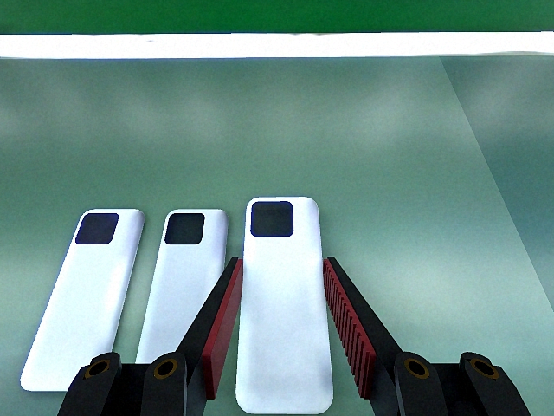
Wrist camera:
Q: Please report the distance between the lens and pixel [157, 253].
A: 0.175 metres
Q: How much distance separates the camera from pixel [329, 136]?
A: 0.220 metres
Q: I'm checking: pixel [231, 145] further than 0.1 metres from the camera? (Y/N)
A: Y
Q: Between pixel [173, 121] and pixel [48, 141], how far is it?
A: 0.130 metres
